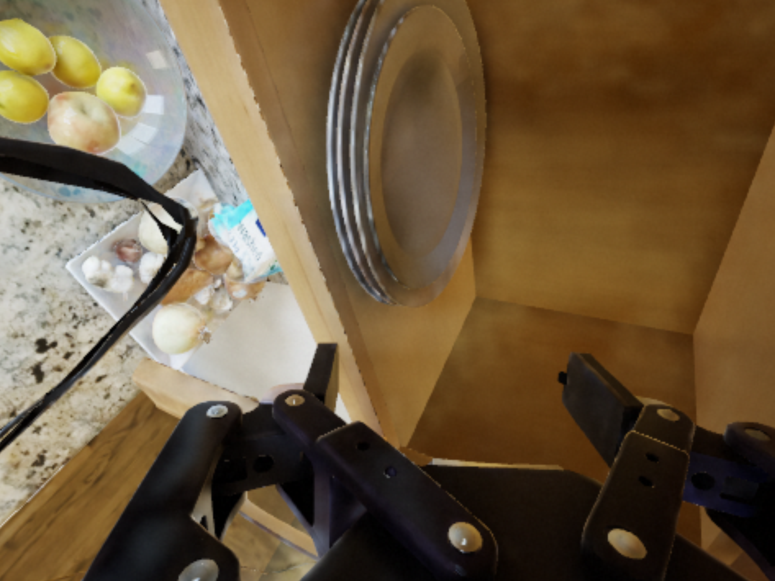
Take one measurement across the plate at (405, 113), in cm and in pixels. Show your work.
Real size ≈ 21.3 cm
Edge pixels: (420, 6), (420, 289)
Size in the image = 289 - 6 = 283 px
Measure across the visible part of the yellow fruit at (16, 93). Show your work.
Real size ≈ 5.6 cm
Edge pixels: (5, 117), (26, 75)
Size in the image = √((26 - 5)² + (117 - 75)²) = 47 px
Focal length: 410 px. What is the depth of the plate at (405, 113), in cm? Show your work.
Depth = focal length · real size / size in the image = 410 · 21.3 / 283 = 30.9 cm
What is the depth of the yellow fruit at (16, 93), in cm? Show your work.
Depth = focal length · real size / size in the image = 410 · 5.6 / 47 = 48.9 cm
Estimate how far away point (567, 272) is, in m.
0.564
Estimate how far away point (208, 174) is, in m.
0.760
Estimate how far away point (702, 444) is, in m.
0.107
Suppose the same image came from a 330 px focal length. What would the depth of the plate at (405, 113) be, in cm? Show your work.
Depth = focal length · real size / size in the image = 330 · 21.3 / 283 = 24.8 cm
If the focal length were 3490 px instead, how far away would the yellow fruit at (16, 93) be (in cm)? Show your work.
Depth = focal length · real size / size in the image = 3490 · 5.6 / 47 = 415.8 cm
